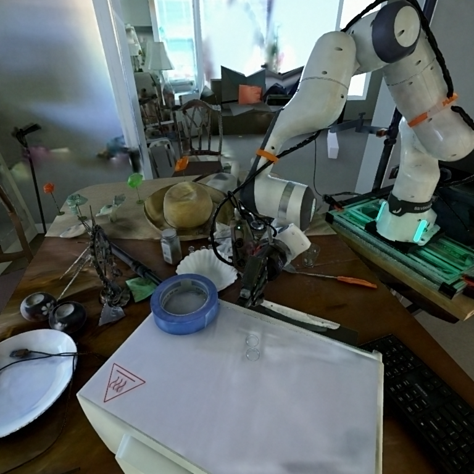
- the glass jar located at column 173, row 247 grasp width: 2.2 in
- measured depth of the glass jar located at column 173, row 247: 32.4 in
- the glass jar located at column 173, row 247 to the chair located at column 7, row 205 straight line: 37.3 in
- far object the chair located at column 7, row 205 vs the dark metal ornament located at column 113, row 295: the chair
